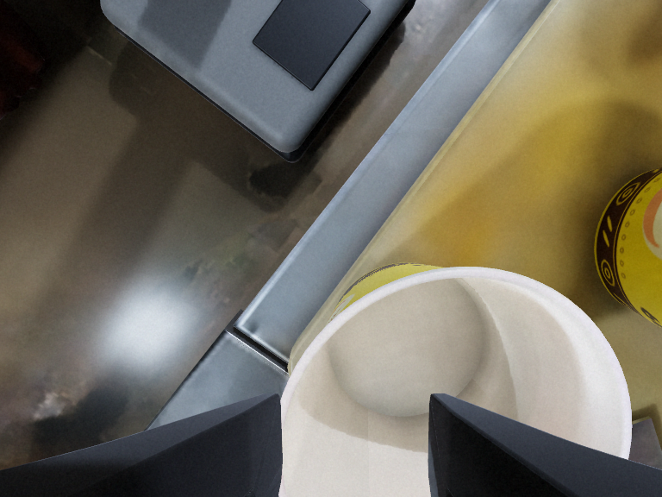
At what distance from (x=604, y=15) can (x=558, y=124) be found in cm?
6.0

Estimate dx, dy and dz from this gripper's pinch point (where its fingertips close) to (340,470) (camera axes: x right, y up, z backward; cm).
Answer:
(0.0, -6.0, -9.7)

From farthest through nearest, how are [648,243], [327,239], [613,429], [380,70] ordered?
1. [380,70]
2. [327,239]
3. [648,243]
4. [613,429]

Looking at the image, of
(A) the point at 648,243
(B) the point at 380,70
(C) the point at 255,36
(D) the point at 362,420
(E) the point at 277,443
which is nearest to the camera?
(E) the point at 277,443

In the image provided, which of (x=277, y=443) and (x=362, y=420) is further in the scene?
(x=362, y=420)

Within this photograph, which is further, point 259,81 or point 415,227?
point 259,81

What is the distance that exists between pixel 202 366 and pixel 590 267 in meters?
0.230

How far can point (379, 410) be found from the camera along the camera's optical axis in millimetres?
216

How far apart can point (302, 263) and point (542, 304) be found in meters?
0.137

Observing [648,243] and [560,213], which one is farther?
[560,213]

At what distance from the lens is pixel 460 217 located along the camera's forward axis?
0.688 feet

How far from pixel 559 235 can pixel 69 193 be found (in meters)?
1.142

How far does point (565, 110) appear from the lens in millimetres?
201

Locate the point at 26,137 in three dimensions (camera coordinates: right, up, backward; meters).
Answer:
(-0.722, 0.265, -1.033)

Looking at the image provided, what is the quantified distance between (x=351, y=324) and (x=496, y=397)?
81 millimetres

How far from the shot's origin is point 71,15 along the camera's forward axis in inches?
39.17

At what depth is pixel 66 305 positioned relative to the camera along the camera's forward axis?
3.565 feet

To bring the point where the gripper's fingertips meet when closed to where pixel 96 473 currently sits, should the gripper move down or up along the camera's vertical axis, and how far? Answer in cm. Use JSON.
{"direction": "up", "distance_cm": 1.6}

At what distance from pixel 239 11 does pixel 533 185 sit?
793 mm

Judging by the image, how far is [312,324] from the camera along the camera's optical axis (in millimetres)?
220

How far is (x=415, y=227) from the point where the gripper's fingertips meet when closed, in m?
0.157

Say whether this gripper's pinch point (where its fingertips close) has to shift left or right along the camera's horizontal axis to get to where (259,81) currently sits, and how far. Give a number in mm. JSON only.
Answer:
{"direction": "left", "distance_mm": 144}

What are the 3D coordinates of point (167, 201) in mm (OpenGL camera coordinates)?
(-404, 118, -1048)

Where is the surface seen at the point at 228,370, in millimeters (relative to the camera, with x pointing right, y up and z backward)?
(-59, -72, -241)

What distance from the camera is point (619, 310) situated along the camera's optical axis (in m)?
0.215

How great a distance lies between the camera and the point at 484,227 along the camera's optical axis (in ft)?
0.689

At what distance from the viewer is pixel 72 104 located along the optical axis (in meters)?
1.021
